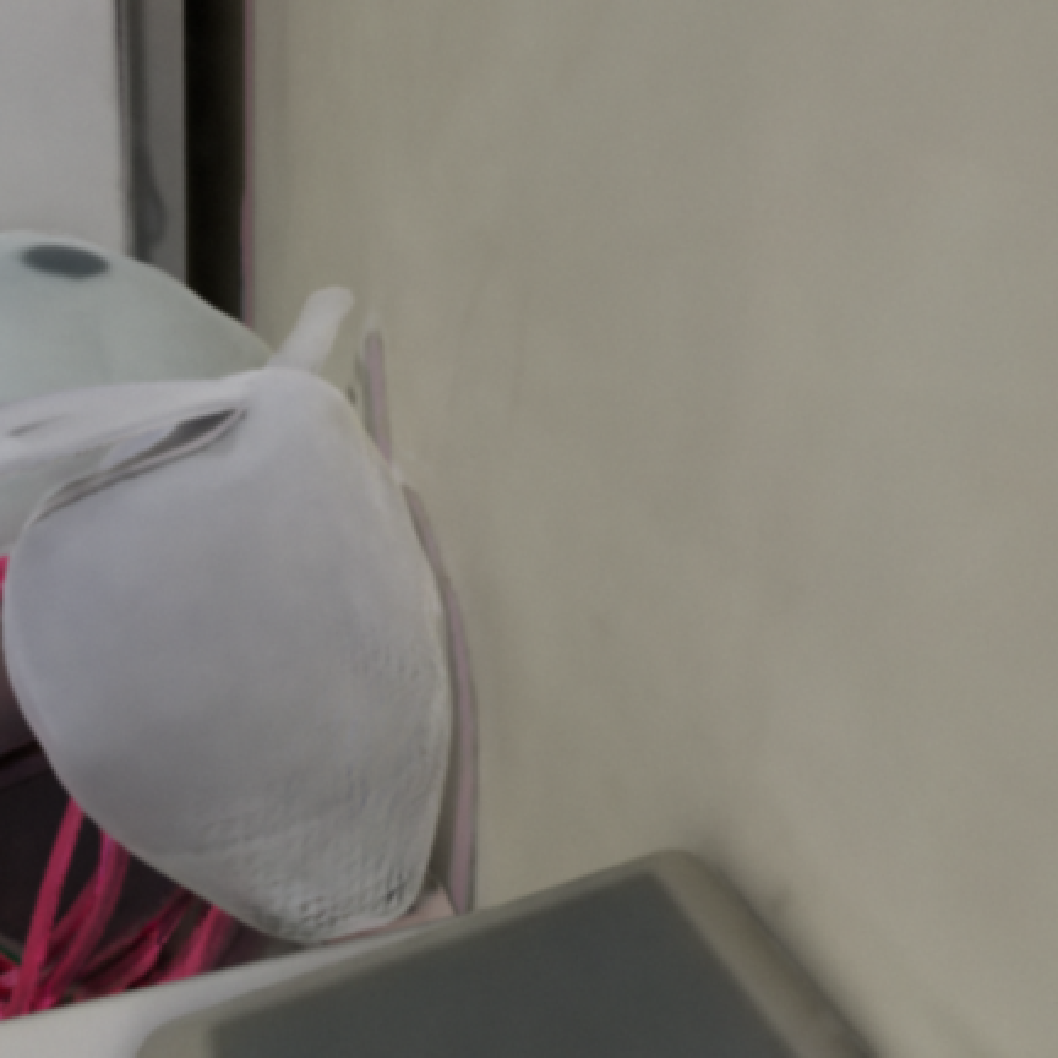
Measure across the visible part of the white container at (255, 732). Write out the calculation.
Physical size ≈ 19.7 cm
Edge pixels: (133, 382), (328, 939)
Apparent size = sqrt((328 - 133)^2 + (939 - 382)^2) = 590 px
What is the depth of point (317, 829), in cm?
28.1
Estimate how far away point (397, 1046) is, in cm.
17.8
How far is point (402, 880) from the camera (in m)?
0.325
